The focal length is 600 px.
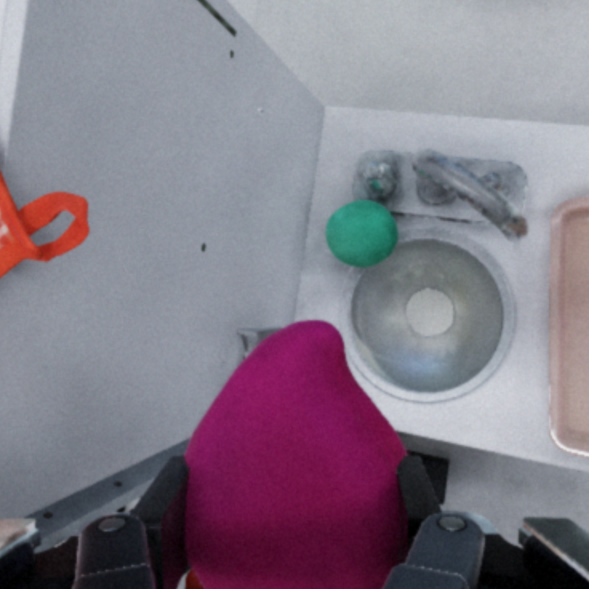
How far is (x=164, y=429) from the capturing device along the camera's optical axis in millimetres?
389

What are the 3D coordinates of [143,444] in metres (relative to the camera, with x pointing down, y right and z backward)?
(0.088, -0.088, -0.368)

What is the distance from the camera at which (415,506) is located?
5.07 inches

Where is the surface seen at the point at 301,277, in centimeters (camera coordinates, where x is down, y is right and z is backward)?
(-1.8, 0.9, -59.8)

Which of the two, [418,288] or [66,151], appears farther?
[418,288]

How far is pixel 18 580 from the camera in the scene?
0.111m

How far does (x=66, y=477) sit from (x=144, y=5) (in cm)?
23.6

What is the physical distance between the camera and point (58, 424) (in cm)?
29.3

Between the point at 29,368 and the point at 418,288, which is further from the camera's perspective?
the point at 418,288

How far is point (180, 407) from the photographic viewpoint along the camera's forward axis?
0.404 metres

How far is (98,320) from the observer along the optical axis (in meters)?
0.308

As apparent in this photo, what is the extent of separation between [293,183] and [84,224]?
340 millimetres

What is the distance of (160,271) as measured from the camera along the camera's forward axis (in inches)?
13.96

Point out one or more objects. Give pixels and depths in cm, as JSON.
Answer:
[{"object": "toy tap spout", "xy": [506, 216], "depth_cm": 39.2}, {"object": "green ball", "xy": [354, 242], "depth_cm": 51.9}, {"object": "pink plush toy", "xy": [300, 453], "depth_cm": 13.9}]

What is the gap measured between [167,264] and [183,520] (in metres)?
0.231

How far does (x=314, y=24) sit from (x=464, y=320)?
69.1 cm

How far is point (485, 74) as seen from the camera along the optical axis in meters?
0.956
